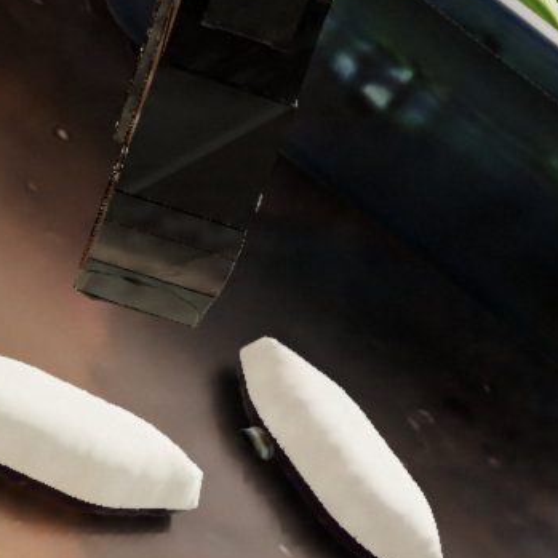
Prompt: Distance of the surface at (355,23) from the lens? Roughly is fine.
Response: 57 cm

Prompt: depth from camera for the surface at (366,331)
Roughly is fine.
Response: 57 cm

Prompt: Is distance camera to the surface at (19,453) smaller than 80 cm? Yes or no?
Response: yes

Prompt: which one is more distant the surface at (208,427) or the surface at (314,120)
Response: the surface at (314,120)

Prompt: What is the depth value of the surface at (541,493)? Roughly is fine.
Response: 56 cm

